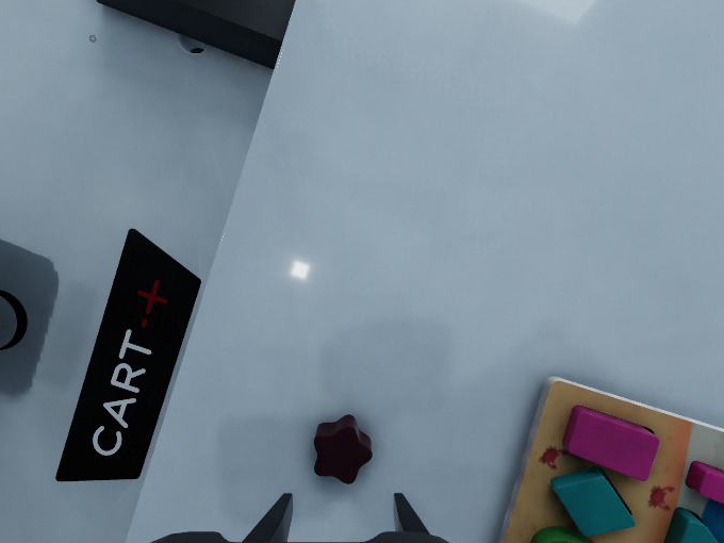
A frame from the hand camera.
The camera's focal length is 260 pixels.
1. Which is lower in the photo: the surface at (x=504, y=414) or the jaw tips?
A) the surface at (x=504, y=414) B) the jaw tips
B)
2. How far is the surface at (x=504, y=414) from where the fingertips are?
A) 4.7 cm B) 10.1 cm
B)
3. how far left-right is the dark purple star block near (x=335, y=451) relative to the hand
0.5 cm to the left
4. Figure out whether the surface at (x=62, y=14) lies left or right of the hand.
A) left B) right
A)
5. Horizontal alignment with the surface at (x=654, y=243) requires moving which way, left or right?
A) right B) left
A)
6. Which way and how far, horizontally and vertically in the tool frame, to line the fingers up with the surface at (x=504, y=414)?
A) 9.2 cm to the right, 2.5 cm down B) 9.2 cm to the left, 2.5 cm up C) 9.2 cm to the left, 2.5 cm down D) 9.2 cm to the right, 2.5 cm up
D)
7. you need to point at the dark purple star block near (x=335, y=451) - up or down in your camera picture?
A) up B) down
A)
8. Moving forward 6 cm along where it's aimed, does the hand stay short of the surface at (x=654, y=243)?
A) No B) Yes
A)
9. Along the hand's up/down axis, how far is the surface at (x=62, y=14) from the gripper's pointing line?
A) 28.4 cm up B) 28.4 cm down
A)
